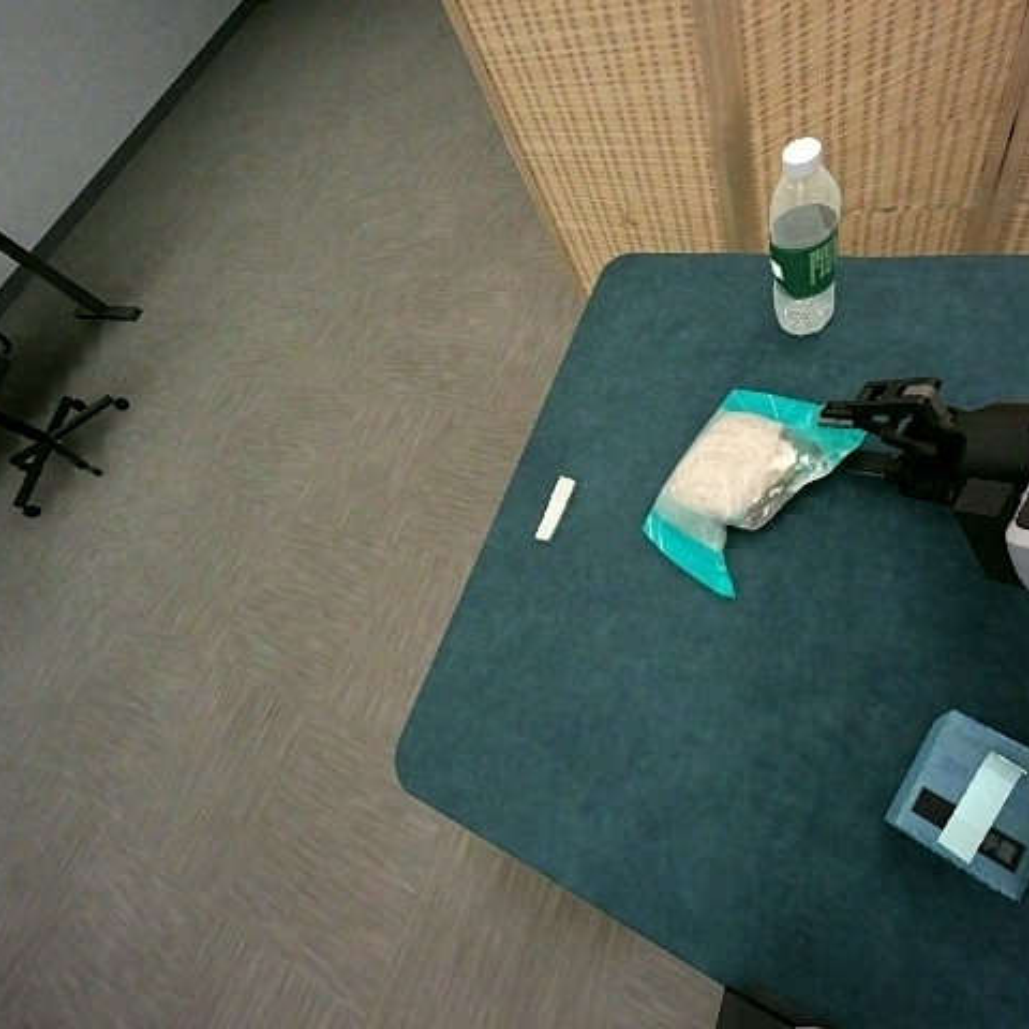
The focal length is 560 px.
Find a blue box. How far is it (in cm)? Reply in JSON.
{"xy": [937, 774], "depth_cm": 36.6}
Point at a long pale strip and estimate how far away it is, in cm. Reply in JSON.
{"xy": [995, 792], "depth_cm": 35.2}
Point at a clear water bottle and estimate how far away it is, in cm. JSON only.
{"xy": [796, 262], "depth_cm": 53.9}
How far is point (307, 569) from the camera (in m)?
1.78
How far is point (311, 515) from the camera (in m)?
1.88
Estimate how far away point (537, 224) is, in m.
2.12
